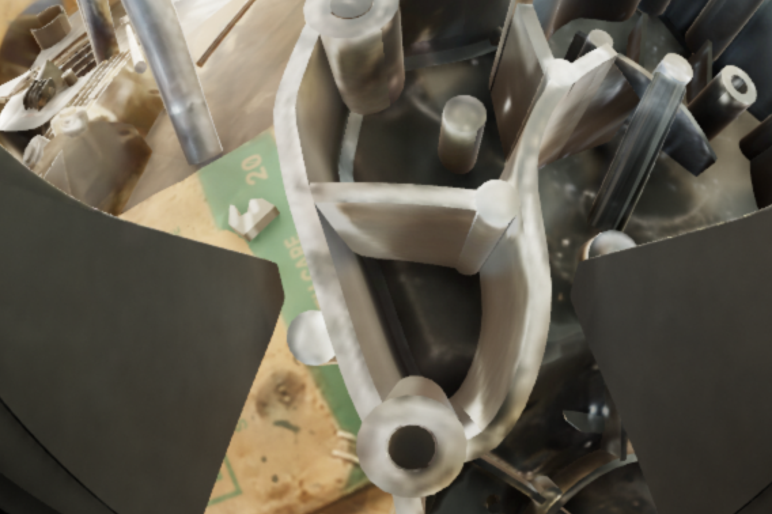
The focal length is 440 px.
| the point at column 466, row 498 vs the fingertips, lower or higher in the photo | Lower. |
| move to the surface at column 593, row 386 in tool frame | Right: 6.3 centimetres, down: 6.4 centimetres, forward: 1.1 centimetres. |
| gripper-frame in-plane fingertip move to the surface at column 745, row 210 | Right: 14.3 centimetres, down: 1.4 centimetres. |
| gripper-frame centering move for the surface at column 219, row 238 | Left: 13.5 centimetres, down: 8.8 centimetres. |
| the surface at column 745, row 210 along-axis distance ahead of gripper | 5.5 centimetres. |
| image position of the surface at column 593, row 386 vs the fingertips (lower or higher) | Lower. |
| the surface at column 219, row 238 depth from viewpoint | 27.3 centimetres. |
